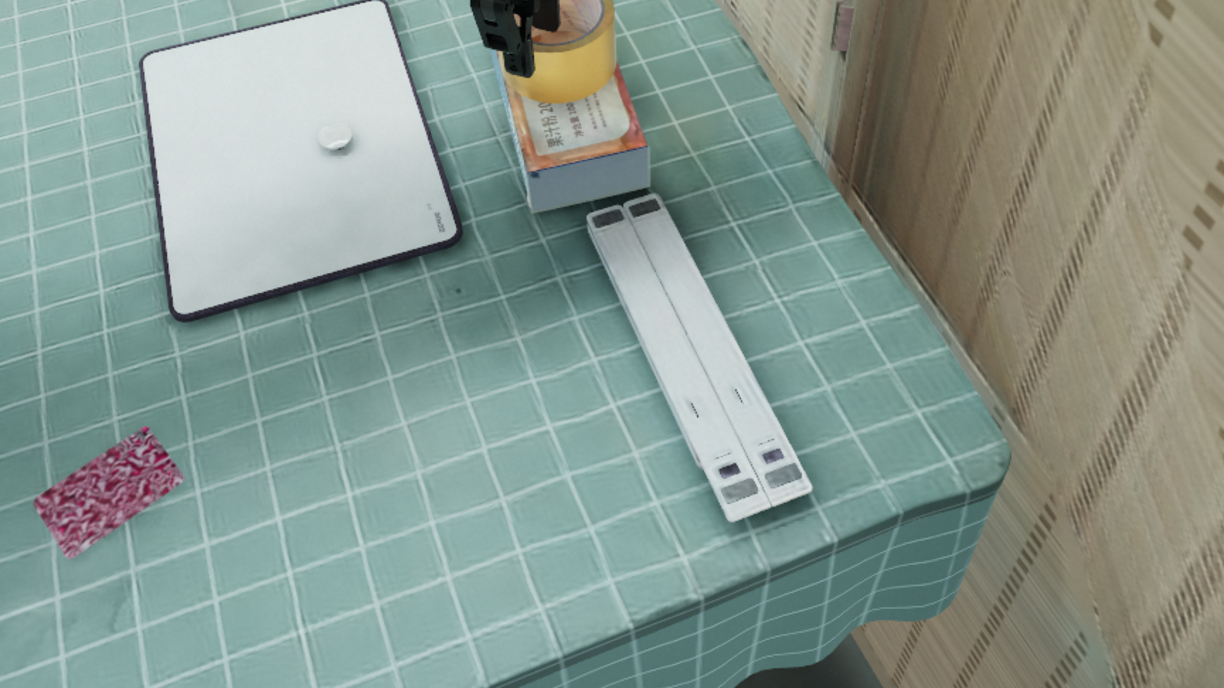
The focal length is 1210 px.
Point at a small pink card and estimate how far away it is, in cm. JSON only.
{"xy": [112, 504], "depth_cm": 81.6}
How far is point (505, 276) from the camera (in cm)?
92.3
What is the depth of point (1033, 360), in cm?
80.5
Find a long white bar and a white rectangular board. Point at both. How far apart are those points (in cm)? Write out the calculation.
Long white bar: pixel (646, 252), depth: about 91.1 cm
White rectangular board: pixel (241, 222), depth: about 95.5 cm
Offset across the image: about 31.9 cm
Depth offset = 95.5 - 91.1 = 4.4 cm
Distance = sqrt(offset across the image^2 + depth offset^2) = sqrt(31.9^2 + 4.4^2) = 32.2 cm
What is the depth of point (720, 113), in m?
1.021
